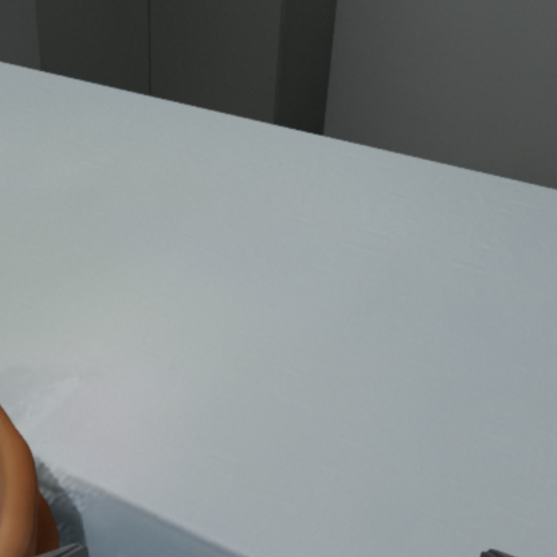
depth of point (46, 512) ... 378 mm
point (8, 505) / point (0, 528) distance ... 11 mm
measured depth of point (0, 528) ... 324 mm
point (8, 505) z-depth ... 333 mm
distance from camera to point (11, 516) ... 327 mm
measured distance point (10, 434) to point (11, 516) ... 49 mm
